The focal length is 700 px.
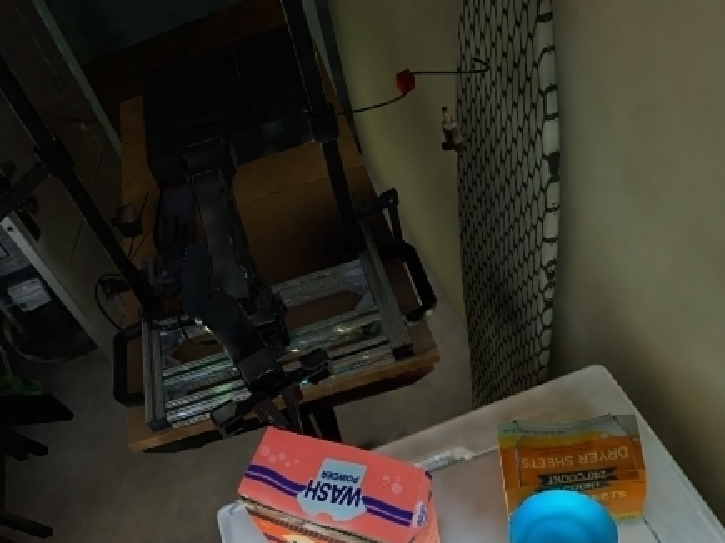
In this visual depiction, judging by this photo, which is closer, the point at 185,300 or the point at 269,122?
the point at 185,300

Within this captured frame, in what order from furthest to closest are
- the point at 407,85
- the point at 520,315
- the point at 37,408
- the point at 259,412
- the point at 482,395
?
the point at 37,408 → the point at 482,395 → the point at 520,315 → the point at 407,85 → the point at 259,412

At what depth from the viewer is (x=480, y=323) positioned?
5.829ft

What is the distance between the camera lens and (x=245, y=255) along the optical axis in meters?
1.173

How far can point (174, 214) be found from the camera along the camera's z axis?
1.626m

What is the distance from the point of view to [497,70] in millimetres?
1249

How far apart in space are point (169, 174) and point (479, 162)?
75.1cm

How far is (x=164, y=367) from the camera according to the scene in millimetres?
1309

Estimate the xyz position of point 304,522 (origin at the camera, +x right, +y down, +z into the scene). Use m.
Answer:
(-0.072, 0.311, 0.842)

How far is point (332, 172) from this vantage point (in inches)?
50.14

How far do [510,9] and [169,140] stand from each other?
35.97 inches

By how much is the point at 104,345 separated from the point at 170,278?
1021 millimetres

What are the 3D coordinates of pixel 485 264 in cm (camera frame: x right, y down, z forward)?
(27.1, -1.4, 160.5)

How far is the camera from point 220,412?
0.941 m

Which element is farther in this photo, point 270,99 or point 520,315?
point 270,99

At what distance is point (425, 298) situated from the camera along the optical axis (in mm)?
1310

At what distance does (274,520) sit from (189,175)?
1.786ft
